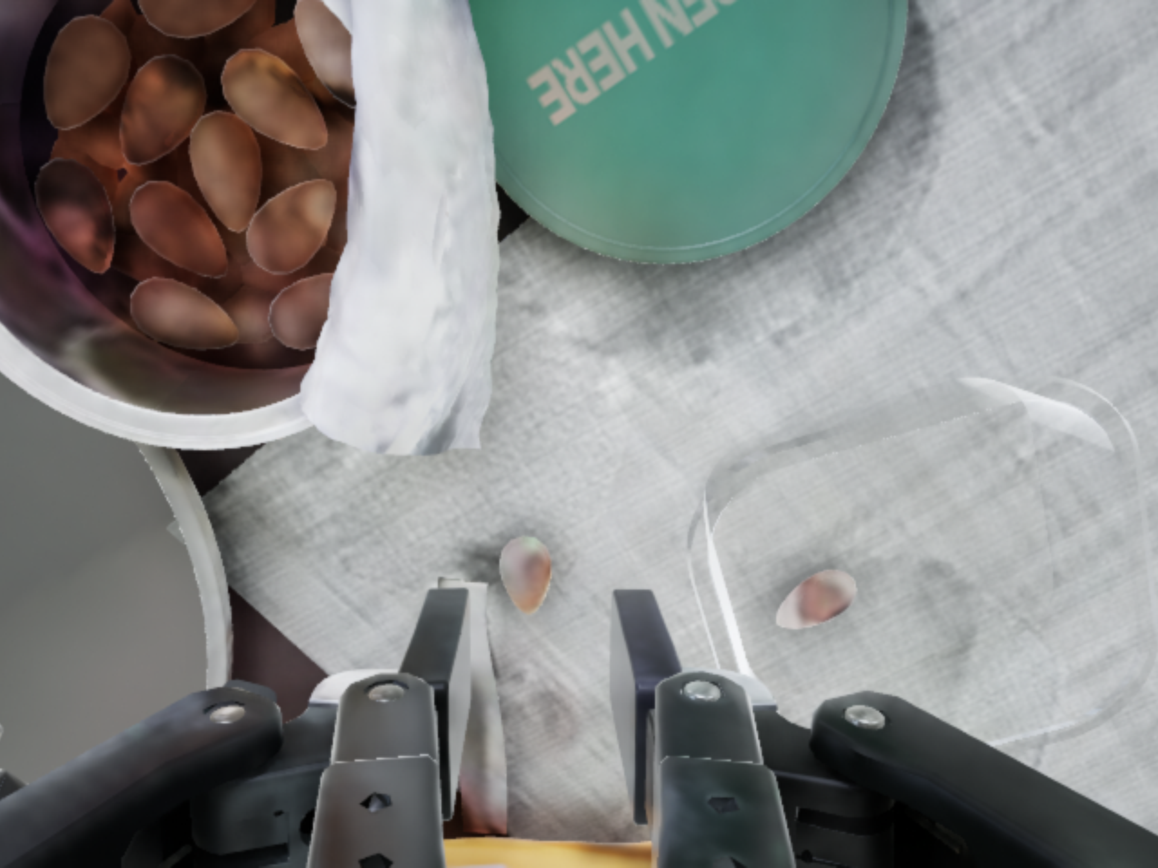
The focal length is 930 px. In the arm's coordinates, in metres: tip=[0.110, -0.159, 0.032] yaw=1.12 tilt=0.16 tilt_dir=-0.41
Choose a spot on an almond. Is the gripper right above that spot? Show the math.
Almond: at (529, 590)
Spot straight below the gripper: (535, 498)
Gap right in the image ≈ -0.002 m
Gap up in the image ≈ -0.020 m
Image right, in the arm's axes = (cos(yaw), sin(yaw)) = (cos(1.12), sin(1.12)) = (0.436, 0.900)
Image up, in the arm's axes = (-sin(yaw), cos(yaw)) = (-0.900, 0.436)
Move = gap right × image right + gap up × image up = -0.002 × (0.436, 0.900) + (-0.020) × (-0.900, 0.436) = (0.017, -0.011) m
Target = tip + move = (0.110, -0.159) + (0.017, -0.011) = (0.127, -0.170) m
Length of the move = √(0.017² + (-0.011)²) = 0.02025 m
Lined up (within 0.02 m)? 0.02025 ≥ 0.02, so no
